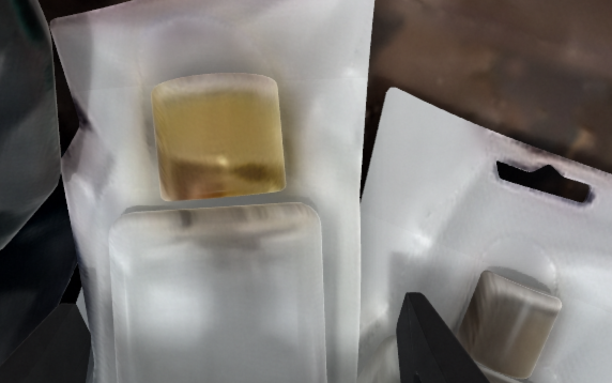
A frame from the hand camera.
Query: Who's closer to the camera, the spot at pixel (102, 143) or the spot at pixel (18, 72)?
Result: the spot at pixel (18, 72)
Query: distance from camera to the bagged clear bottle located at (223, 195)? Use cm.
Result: about 9.9 cm
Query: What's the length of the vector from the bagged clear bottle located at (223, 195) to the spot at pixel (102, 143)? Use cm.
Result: about 3.6 cm
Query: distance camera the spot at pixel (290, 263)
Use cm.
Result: about 10.5 cm
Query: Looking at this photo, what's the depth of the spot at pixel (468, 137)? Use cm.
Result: about 12.1 cm
